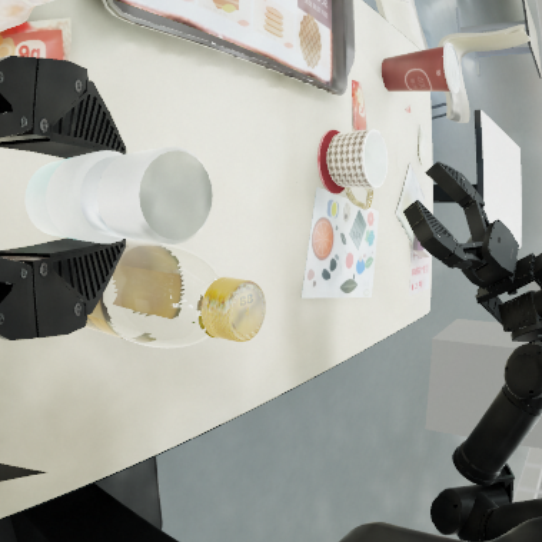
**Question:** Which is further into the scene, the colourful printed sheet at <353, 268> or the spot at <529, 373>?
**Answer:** That would be the colourful printed sheet at <353, 268>.

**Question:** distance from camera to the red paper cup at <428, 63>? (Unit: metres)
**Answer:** That's 0.692 metres.

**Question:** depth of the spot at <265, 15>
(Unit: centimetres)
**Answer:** Its depth is about 48.5 centimetres.

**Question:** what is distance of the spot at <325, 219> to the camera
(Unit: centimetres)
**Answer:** Roughly 63.2 centimetres.

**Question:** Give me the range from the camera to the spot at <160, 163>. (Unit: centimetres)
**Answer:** Roughly 13.4 centimetres.

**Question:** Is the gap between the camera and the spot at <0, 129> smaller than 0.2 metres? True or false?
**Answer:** true

